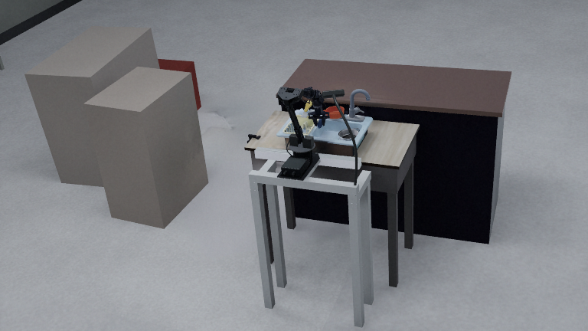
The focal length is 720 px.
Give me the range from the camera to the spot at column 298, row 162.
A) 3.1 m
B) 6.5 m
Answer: A)
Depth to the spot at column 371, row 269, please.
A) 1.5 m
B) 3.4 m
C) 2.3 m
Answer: B)
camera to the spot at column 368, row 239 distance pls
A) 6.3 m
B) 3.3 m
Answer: B)
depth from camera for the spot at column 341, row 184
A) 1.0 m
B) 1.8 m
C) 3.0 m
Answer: C)
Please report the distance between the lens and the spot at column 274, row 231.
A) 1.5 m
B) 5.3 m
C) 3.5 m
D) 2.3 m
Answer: C)
